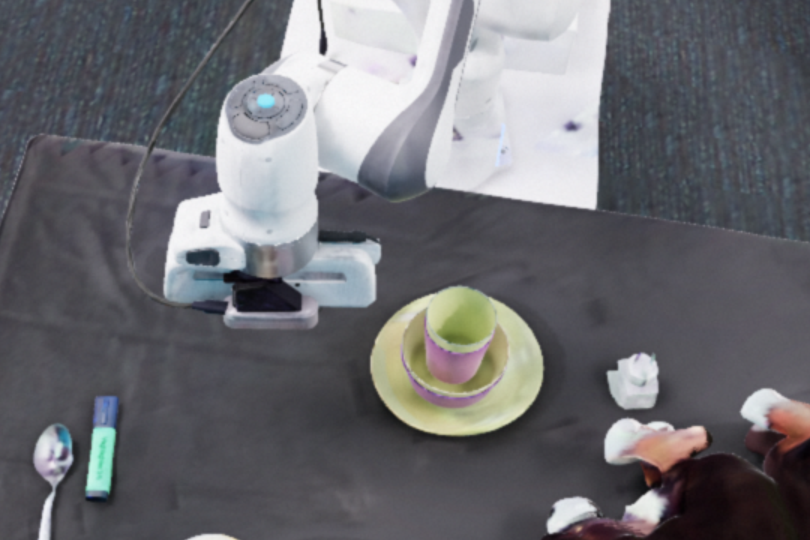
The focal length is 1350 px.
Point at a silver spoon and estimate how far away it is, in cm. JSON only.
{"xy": [50, 444], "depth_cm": 141.3}
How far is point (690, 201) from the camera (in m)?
2.449
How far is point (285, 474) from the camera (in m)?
1.432
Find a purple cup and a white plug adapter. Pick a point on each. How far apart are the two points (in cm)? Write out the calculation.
Purple cup: pixel (452, 363), depth: about 144.6 cm
White plug adapter: pixel (635, 393), depth: about 150.7 cm
Offset in the image plane: about 20.7 cm
Depth offset = 150.7 - 144.6 = 6.1 cm
Total distance = sqrt(offset in the image plane^2 + depth offset^2) = sqrt(20.7^2 + 6.1^2) = 21.6 cm
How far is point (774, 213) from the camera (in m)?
2.454
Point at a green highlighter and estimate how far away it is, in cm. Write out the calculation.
Location: (105, 458)
Edges: (96, 502), (105, 427)
Span in pixels = sqrt((105 - 96)^2 + (502 - 427)^2) = 76 px
Physical span: about 8.3 cm
Distance = focal length * physical span / span in pixels = 1350 * 8.3 / 76 = 147.4 cm
